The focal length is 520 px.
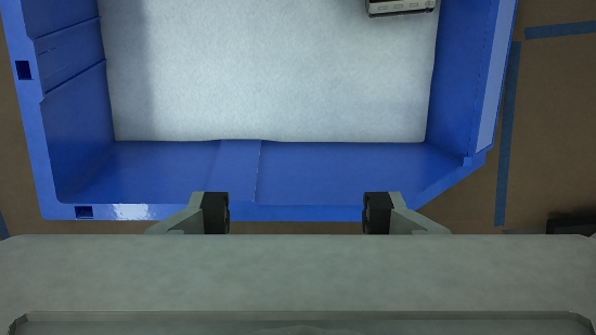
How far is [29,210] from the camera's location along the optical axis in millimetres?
496

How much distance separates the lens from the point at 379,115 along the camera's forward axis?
1.404ft

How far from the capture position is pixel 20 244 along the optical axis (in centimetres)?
15.8

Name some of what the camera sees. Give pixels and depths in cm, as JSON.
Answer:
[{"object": "blue bin", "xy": [310, 172], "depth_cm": 38.4}]

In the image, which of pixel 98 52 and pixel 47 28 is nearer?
pixel 47 28

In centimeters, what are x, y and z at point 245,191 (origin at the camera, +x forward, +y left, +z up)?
(35.0, 3.6, -1.6)

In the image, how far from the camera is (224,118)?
0.426m

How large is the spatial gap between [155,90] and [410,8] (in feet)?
0.679

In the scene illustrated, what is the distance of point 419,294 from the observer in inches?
5.49

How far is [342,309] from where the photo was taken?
134 mm

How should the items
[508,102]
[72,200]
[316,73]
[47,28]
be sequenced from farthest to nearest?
[508,102], [316,73], [72,200], [47,28]

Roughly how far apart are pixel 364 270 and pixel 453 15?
29.5 centimetres

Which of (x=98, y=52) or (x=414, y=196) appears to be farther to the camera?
(x=98, y=52)

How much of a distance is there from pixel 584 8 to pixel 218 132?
0.320 meters

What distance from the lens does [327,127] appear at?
0.431 metres

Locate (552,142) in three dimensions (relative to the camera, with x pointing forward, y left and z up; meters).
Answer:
(0.478, -0.232, 0.023)

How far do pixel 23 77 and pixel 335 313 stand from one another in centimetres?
26.2

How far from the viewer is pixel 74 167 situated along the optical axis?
359mm
